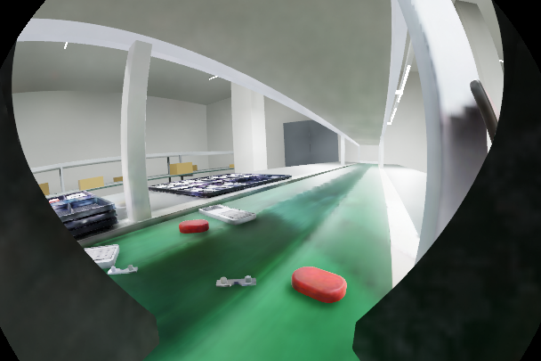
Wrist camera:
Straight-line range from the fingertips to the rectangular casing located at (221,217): 13.9 inches.
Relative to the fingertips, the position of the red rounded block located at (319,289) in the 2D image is higher.
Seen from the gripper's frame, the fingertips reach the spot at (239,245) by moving 1.5 inches to the left, 0.5 inches up and 9.4 inches forward.
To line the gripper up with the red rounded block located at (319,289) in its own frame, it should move 1.9 inches to the right and 0.7 inches down.
